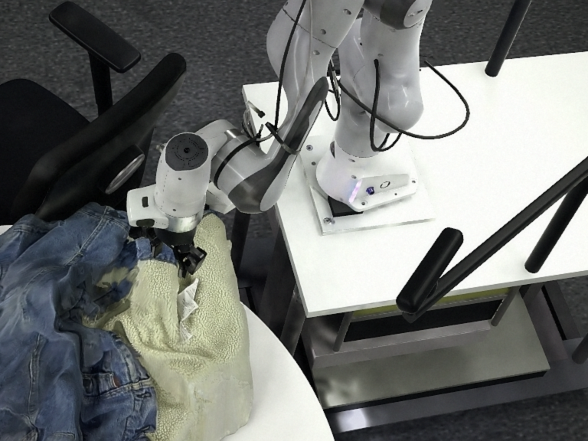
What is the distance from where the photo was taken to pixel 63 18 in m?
2.678

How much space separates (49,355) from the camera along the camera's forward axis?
6.867ft

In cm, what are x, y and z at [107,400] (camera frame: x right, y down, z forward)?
(-34.2, 32.9, 209.8)

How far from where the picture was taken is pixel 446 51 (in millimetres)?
3846

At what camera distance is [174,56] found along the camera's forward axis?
235.0 cm

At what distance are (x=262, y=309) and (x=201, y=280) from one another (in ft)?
2.342

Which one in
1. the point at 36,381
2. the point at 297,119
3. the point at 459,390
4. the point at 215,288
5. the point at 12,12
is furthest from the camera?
the point at 12,12

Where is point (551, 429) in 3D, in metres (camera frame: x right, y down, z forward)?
(0.698, 0.565, 3.103)

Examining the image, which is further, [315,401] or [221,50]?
[221,50]

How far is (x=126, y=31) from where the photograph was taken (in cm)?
367.6

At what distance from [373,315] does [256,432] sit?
598 millimetres

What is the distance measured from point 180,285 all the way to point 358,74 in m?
0.532

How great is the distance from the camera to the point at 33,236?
7.402ft

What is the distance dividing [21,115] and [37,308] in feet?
2.840

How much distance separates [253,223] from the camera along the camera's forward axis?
3326 millimetres

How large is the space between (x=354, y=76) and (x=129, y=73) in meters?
1.544

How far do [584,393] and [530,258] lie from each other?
3.012 ft

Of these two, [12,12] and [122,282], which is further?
[12,12]

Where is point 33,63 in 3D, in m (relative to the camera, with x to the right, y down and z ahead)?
(-0.806, -0.484, 3.542)

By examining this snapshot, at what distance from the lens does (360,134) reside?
2.276 meters

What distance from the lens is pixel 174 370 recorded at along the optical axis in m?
2.106

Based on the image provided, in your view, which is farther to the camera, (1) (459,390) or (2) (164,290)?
(1) (459,390)

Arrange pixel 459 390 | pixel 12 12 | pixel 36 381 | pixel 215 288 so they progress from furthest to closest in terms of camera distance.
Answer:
pixel 12 12 → pixel 459 390 → pixel 215 288 → pixel 36 381
